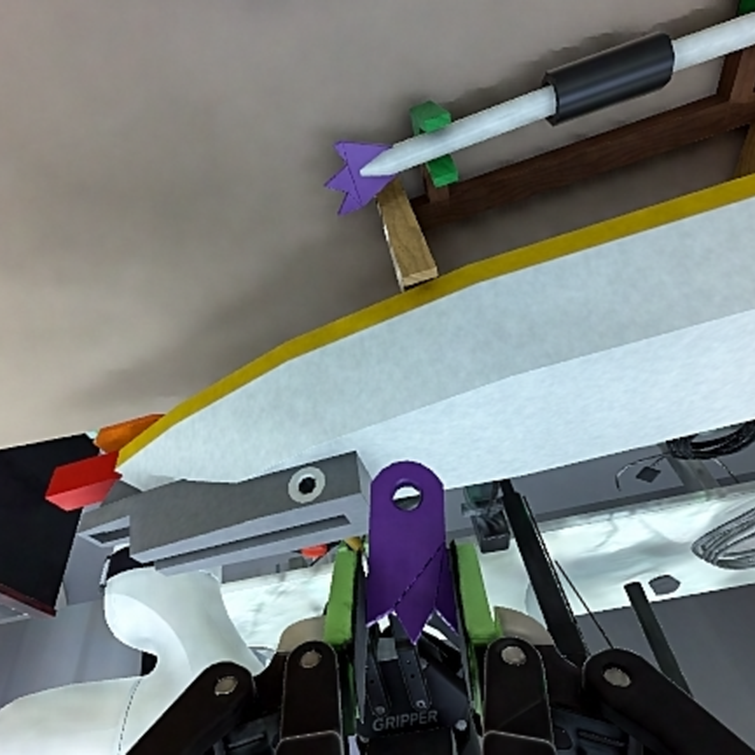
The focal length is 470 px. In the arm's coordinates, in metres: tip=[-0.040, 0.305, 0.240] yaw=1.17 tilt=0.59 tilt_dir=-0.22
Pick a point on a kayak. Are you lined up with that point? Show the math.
Kayak: at (436, 369)
Where the gripper would land: (338, 223)
Error right in the image ≈ 0.031 m
Error up in the image ≈ -0.009 m
Image right, in the arm's axes = (cos(yaw), sin(yaw)) = (cos(1.17), sin(1.17)) = (0.390, 0.921)
Image up, in the arm's axes = (-sin(yaw), cos(yaw)) = (-0.921, 0.390)
Move = error right * image right + error up * image up = 0.031 * (0.390, 0.921) + (-0.009) * (-0.921, 0.390) = (0.020, 0.025) m
Target = tip + move = (-0.040, 0.305) + (0.020, 0.025) = (-0.020, 0.330) m
Distance to move = sqrt(0.020^2 + 0.025^2) = 0.032 m
Lined up (within 0.02 m)? 0.032 >= 0.02, so no
